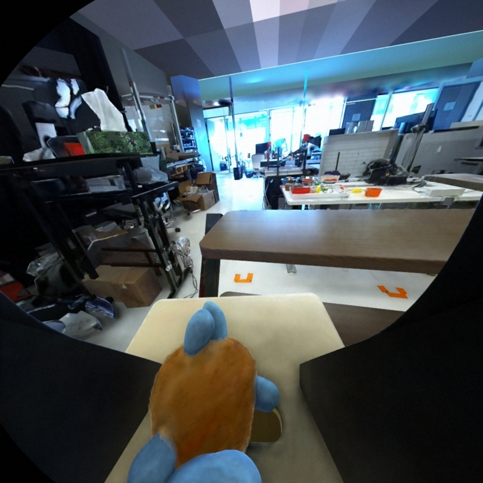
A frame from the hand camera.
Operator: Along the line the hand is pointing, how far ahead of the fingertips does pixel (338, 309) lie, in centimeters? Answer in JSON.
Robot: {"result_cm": 16.1}
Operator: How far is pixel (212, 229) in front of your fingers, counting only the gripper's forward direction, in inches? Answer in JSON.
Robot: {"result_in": 6.0}
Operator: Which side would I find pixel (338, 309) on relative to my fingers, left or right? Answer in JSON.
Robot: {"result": "right"}
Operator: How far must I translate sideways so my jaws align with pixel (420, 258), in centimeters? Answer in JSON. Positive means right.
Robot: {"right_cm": 17.2}
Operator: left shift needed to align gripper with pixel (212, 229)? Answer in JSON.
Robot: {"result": true}
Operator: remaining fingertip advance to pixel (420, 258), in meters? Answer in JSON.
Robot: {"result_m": 0.057}
